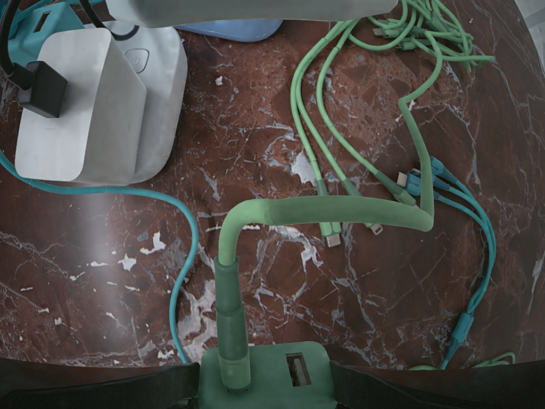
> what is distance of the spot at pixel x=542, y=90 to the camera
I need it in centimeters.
20.6 centimeters.
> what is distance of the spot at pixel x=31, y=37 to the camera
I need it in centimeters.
7.2 centimeters.
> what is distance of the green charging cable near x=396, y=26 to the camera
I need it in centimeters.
16.4 centimeters.
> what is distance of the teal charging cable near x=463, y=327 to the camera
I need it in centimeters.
17.4 centimeters.
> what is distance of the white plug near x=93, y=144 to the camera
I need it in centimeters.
7.5 centimeters.
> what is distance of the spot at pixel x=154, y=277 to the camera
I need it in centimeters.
15.5 centimeters.
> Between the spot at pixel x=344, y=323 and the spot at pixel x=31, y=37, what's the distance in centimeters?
23.9 centimeters.
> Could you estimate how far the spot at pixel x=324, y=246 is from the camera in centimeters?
16.8 centimeters.
